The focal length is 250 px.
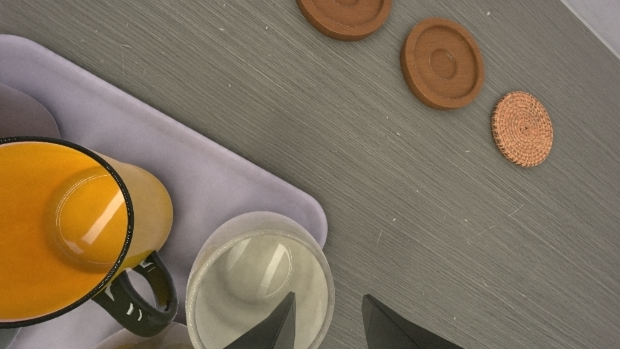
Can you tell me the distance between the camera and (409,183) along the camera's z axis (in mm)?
269

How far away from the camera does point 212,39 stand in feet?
0.76

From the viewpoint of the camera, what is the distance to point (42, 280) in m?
0.15

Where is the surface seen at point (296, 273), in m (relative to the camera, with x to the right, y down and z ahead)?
(-0.012, 0.086, 0.217)

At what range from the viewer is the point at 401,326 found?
3.04 inches

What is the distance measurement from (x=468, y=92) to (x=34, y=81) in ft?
1.34

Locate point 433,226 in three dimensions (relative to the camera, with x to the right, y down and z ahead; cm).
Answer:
(13.4, 5.7, 27.1)

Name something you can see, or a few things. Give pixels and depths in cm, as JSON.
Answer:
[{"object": "brown coaster", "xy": [438, 63], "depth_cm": 29.2}, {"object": "woven coaster", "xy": [523, 141], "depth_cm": 30.7}, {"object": "yellow cup", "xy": [117, 216], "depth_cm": 19.0}]

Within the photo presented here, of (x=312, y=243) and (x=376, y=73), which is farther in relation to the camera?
(x=376, y=73)

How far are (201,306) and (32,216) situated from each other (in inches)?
4.95

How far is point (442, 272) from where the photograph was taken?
0.27 m

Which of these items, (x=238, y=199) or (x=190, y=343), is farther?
(x=238, y=199)

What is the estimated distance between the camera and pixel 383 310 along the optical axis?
3.67 inches

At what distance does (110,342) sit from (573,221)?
0.49 meters

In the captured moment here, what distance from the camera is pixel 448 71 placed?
294mm

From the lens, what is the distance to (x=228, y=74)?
0.762 feet

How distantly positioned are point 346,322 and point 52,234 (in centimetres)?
24.5

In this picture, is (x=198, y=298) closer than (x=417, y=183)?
Yes
